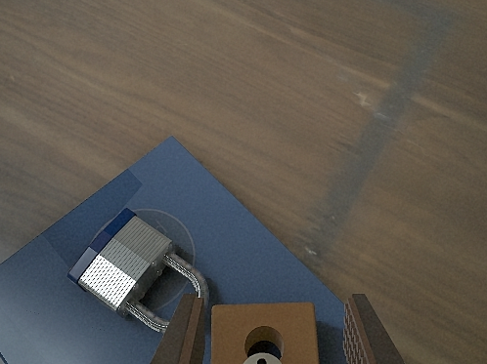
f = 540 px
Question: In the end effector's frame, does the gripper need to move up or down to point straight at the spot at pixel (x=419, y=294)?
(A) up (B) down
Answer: B

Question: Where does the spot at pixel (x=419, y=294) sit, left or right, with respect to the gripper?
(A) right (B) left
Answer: A

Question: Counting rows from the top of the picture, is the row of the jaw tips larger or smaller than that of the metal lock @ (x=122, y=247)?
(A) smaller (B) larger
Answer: B

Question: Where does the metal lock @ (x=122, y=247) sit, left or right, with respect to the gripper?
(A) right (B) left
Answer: B

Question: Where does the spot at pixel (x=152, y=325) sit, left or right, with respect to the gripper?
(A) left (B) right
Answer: A

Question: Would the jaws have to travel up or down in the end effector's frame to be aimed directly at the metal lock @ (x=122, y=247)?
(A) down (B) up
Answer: A

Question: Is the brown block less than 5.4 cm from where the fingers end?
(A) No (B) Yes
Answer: A

